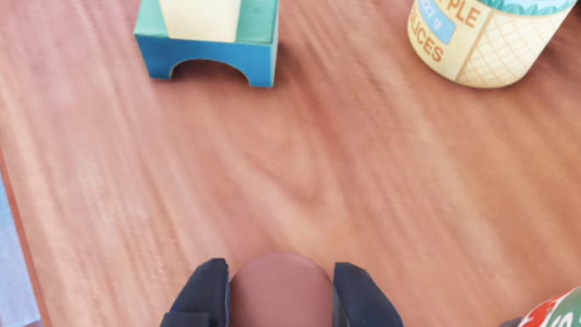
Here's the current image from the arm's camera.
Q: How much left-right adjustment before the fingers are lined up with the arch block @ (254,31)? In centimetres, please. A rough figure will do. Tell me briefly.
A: Around 1 cm to the left.
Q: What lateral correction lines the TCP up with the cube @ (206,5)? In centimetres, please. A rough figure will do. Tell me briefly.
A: 3 cm to the left, roughly.
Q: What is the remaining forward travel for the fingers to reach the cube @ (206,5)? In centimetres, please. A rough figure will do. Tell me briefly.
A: Estimated 5 cm.
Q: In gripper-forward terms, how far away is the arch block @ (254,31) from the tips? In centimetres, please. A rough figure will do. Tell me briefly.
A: 7 cm from the fingertips.
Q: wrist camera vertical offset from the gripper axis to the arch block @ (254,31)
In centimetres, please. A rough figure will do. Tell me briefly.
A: I'd say 9 cm up.
